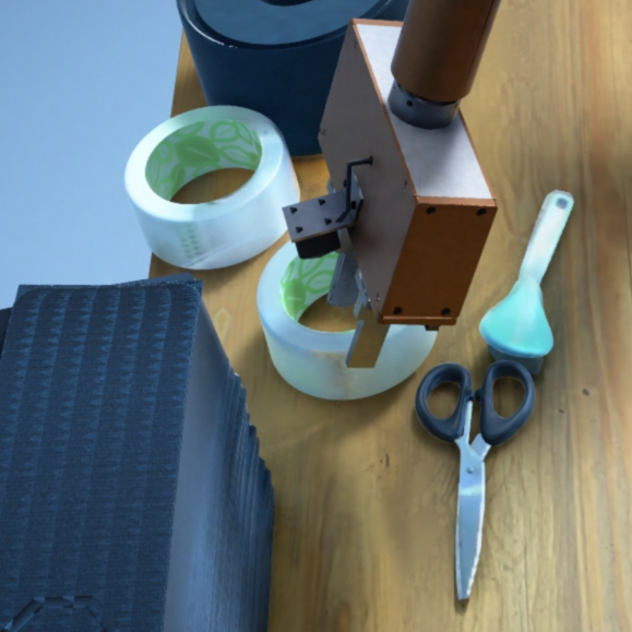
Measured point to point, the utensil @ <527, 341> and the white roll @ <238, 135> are 27 centimetres apart.
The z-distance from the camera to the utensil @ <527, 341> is 121 centimetres.
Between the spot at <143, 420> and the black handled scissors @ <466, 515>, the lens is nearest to the spot at <143, 420>.
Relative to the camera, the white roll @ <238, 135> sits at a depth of 137 centimetres.
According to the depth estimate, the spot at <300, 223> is 114 centimetres from the camera.
